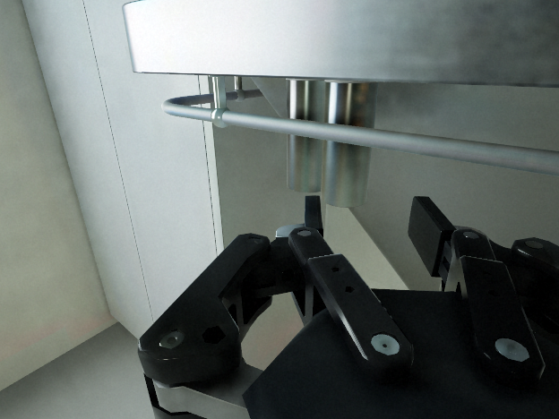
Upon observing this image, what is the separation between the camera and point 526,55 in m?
0.113

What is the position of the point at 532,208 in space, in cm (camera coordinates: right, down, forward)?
(18.4, -0.1, 23.9)

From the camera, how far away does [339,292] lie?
0.085 meters

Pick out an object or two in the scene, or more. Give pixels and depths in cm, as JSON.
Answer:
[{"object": "cabinet door", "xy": [58, 16], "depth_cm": 65.9}]

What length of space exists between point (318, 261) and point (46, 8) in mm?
876

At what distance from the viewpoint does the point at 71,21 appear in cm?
63.3

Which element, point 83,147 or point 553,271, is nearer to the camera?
point 553,271

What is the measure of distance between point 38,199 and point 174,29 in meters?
0.876

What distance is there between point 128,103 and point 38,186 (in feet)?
1.568

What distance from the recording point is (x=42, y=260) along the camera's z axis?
0.929 metres

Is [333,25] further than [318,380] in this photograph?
Yes

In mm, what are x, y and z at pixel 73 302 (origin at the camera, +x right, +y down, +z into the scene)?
(-633, 286, 1027)

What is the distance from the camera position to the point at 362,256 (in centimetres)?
78.7

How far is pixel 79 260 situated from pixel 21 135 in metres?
0.385

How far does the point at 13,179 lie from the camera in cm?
83.1

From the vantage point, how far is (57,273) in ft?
3.179

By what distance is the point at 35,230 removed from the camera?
89.6 centimetres
